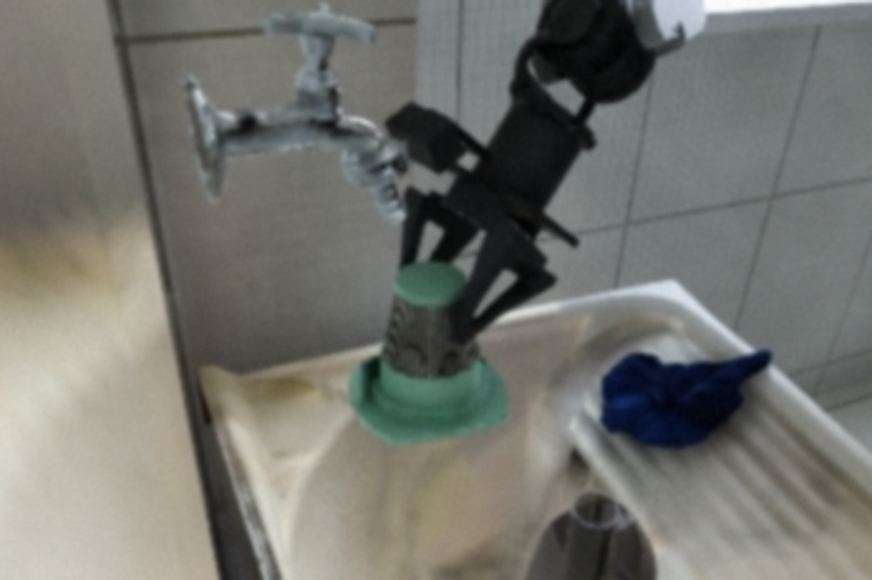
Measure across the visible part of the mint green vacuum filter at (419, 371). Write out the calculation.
Real span: about 9.9 cm
Endpoints: (393, 300), (443, 438)
Apparent span = sqrt((443 - 393)^2 + (438 - 300)^2) = 147 px
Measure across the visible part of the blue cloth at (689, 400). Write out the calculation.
Real span: about 13.3 cm
Endpoints: (605, 402), (743, 399)
Apparent span = sqrt((743 - 605)^2 + (402 - 399)^2) = 138 px
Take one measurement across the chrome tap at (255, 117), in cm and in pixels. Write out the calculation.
Real span: about 9.0 cm
Endpoints: (186, 110), (380, 131)
Apparent span = sqrt((380 - 186)^2 + (131 - 110)^2) = 195 px
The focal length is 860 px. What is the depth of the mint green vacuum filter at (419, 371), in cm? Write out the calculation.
Distance = focal length * real span / apparent span = 860 * 9.9 / 147 = 57.9 cm
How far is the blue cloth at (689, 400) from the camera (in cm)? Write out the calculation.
Distance = focal length * real span / apparent span = 860 * 13.3 / 138 = 82.9 cm
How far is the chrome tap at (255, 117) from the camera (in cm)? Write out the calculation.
Distance = focal length * real span / apparent span = 860 * 9.0 / 195 = 39.7 cm
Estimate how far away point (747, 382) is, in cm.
85.4
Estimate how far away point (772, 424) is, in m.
0.817
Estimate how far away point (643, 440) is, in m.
0.812
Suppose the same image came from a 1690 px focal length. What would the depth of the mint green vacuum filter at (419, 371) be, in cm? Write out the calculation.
Distance = focal length * real span / apparent span = 1690 * 9.9 / 147 = 113.8 cm
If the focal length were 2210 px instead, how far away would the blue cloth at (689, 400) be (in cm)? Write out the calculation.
Distance = focal length * real span / apparent span = 2210 * 13.3 / 138 = 213.0 cm
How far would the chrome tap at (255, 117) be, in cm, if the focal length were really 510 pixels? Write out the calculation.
Distance = focal length * real span / apparent span = 510 * 9.0 / 195 = 23.5 cm
